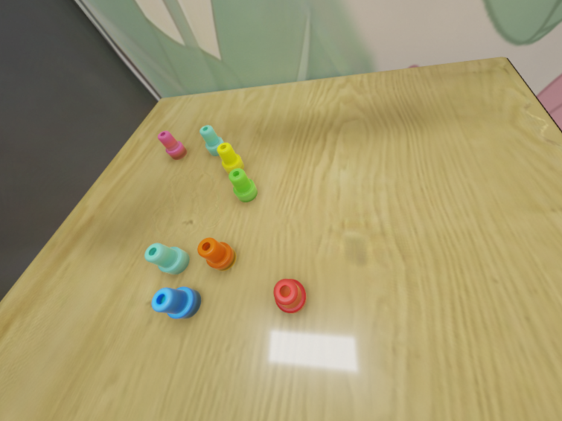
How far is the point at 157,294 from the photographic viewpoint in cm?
15.9

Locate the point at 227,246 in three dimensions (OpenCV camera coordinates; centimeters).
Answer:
(-5.3, 3.6, 19.4)

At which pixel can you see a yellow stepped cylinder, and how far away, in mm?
(225,153), 235 mm

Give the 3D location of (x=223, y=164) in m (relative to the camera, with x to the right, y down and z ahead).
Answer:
(-0.075, -0.060, 0.255)

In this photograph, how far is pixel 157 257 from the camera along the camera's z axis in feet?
0.584

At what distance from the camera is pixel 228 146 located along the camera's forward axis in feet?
0.776

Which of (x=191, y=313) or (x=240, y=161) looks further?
(x=240, y=161)

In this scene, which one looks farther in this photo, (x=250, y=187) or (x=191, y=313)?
(x=250, y=187)

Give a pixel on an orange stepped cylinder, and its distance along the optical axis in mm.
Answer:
[213, 249], 170 mm

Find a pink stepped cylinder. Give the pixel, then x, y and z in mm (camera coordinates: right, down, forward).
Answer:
[178, 152], at (-154, -87, 293)

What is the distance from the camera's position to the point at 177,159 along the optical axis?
302 millimetres

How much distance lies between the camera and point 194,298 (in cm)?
17.8

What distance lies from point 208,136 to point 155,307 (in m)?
0.208

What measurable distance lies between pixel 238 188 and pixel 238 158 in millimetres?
59

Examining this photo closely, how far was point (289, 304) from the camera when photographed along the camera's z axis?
0.139 metres

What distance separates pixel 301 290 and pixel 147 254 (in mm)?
143

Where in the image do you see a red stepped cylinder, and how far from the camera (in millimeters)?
(287, 302), 138 millimeters

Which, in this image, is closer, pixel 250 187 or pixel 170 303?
pixel 170 303

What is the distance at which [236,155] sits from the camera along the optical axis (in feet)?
0.825

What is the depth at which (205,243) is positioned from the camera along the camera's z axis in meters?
0.177

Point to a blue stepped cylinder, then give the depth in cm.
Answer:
(176, 304), 16.1 cm

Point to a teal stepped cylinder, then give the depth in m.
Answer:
(207, 134), 0.262 m
